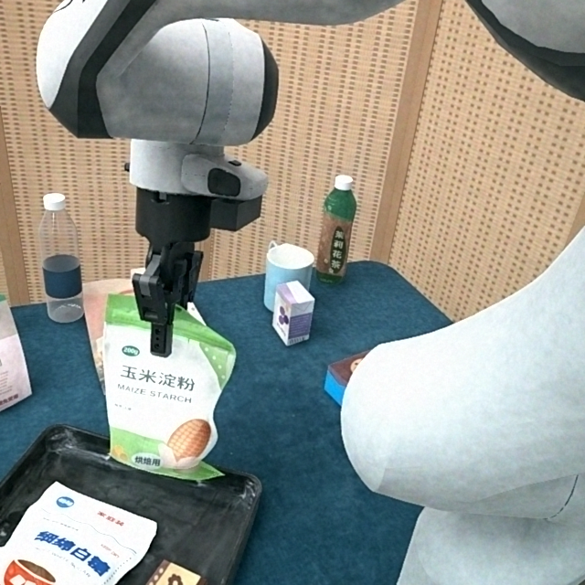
Euclidean the drink bottle near (336, 239)–the clear plastic bottle near (63, 290) ... 494 millimeters
the drink bottle near (336, 239) z-depth ... 1163 millimeters
camera depth of the clear plastic bottle near (63, 290) ... 987 millimeters
the point at (223, 303) distance from viewpoint ... 1125 millimeters
